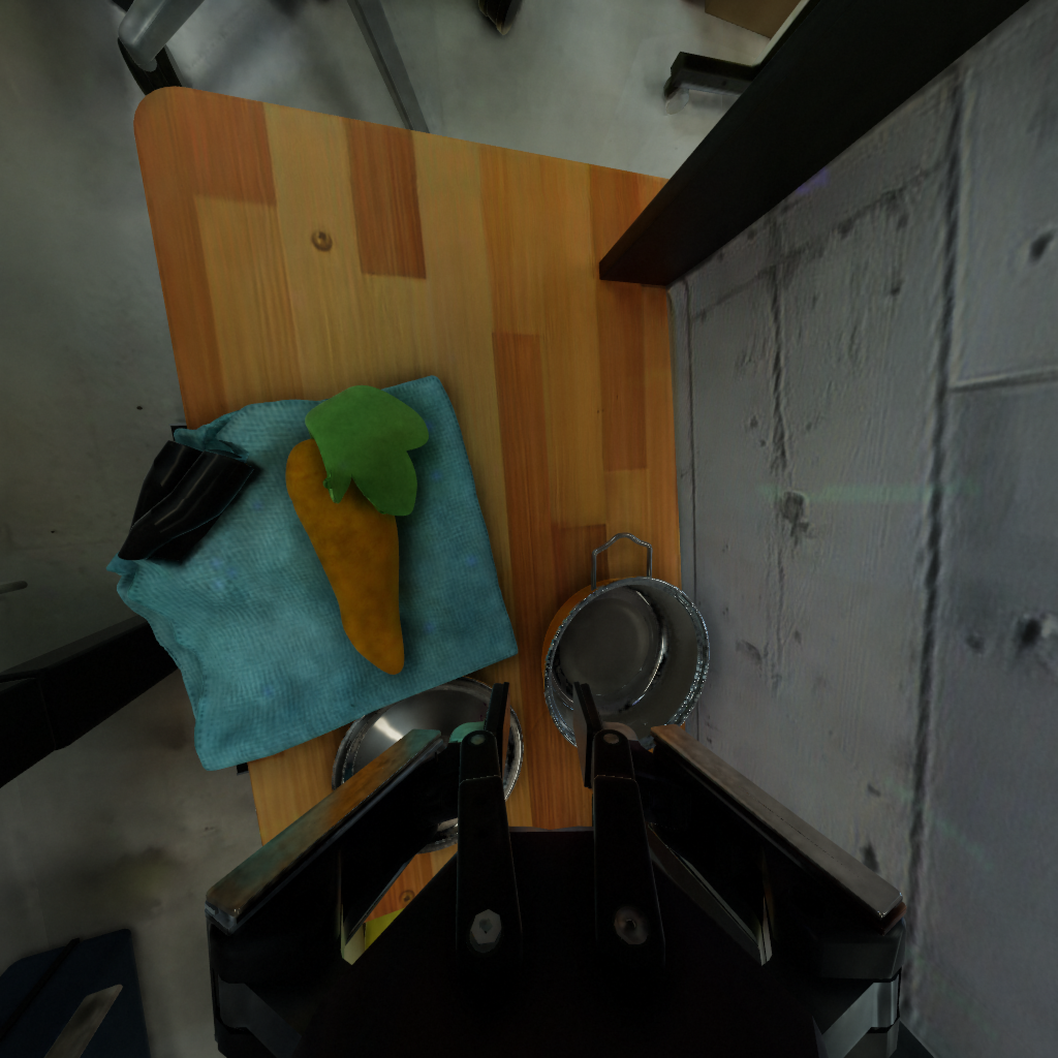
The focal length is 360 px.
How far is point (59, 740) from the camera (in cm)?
30.6
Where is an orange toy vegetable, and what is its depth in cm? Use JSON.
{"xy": [364, 442], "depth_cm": 13.4}
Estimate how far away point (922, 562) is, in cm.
12.1
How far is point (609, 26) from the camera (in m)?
0.759
